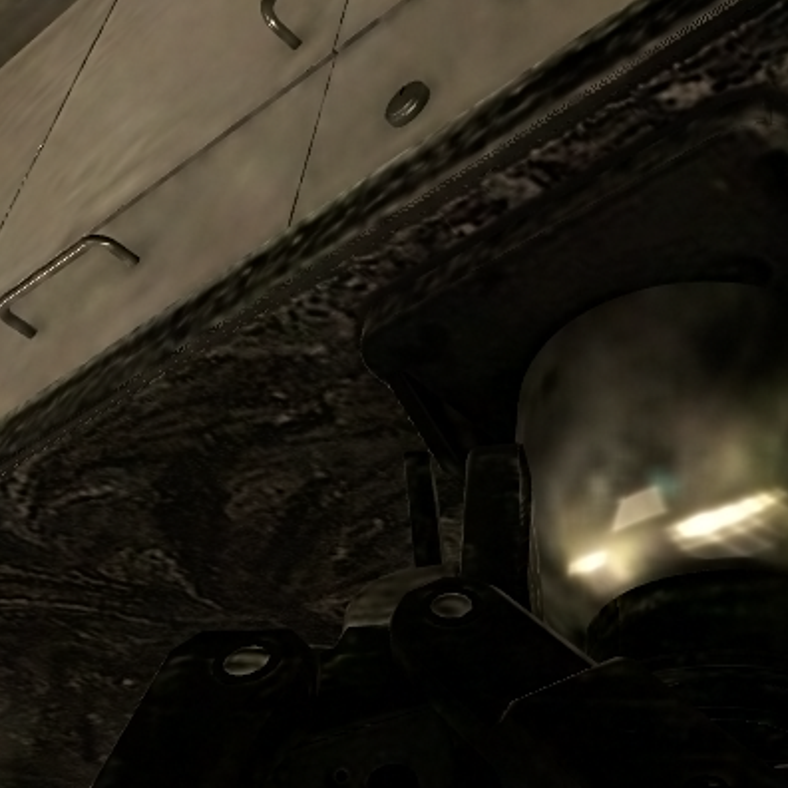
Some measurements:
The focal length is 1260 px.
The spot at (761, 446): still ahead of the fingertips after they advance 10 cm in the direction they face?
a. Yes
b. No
a.
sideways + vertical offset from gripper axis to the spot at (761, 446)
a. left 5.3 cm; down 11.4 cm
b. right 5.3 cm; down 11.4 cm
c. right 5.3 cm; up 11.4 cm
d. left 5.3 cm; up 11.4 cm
b.
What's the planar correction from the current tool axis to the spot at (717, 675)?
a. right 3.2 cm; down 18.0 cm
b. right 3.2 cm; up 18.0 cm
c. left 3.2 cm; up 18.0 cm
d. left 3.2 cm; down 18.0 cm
a.
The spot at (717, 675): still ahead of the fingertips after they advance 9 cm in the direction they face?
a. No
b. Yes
b.
